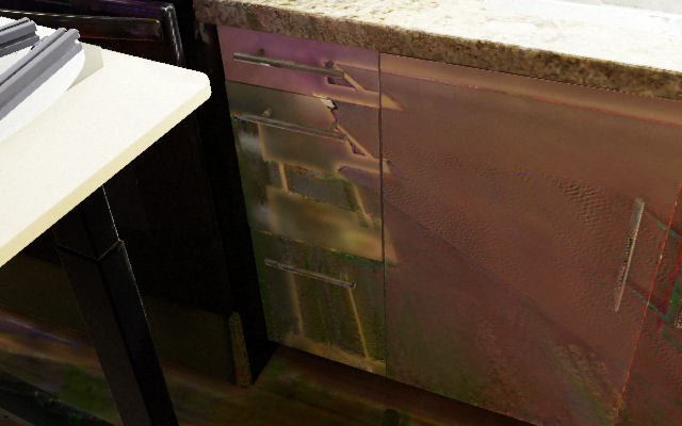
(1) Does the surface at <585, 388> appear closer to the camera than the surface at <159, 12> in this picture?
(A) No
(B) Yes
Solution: A
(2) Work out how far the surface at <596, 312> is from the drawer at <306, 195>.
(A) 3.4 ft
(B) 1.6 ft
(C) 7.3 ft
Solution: B
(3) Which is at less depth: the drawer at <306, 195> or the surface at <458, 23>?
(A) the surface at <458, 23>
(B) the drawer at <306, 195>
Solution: A
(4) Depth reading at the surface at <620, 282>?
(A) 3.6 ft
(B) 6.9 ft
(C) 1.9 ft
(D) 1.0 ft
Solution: A
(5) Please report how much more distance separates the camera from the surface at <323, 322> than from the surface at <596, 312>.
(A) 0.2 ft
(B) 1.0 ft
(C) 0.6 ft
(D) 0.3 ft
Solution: B
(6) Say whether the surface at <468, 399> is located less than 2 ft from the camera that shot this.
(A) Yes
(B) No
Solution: B
